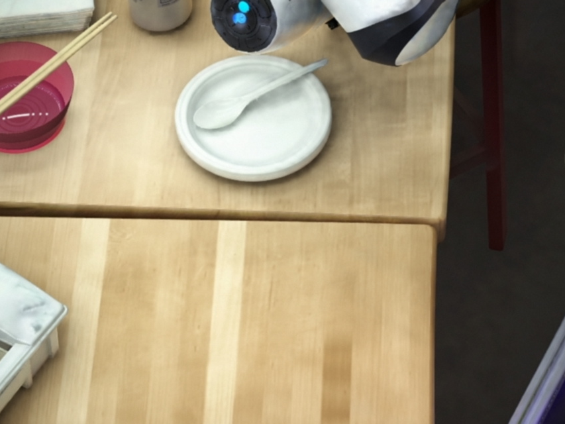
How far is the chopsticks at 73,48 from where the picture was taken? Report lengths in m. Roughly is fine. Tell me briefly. It's 2.1 m away.
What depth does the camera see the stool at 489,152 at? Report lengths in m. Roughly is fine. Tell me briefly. Maybe 3.0 m.
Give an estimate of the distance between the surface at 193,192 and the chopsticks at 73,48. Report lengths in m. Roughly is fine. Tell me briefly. approx 0.2 m
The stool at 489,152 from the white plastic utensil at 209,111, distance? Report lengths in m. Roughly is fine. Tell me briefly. Estimated: 1.0 m.
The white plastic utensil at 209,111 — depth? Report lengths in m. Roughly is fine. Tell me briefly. The depth is 2.1 m.
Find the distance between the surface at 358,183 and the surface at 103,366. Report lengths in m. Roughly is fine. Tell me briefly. Estimated: 0.3 m.
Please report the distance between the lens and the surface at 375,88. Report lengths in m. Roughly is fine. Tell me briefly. 2.1 m.
